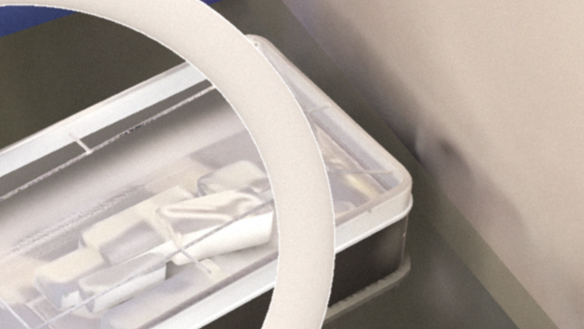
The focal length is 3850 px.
Between the point at column 268, row 76 and the point at column 259, row 205, the one that comes first in depth is the point at column 268, row 76.
Between the point at column 332, row 297 and the point at column 308, row 271, the one that comes first in depth is the point at column 308, row 271.
Between the point at column 234, row 278 and the point at column 289, row 134, the one that comes first in depth is the point at column 289, row 134.
The real-world distance between the point at column 268, row 76 and the point at column 234, row 278 is approximately 21.0 cm.
The camera is separated from the point at column 195, row 60 by 93.5 cm.
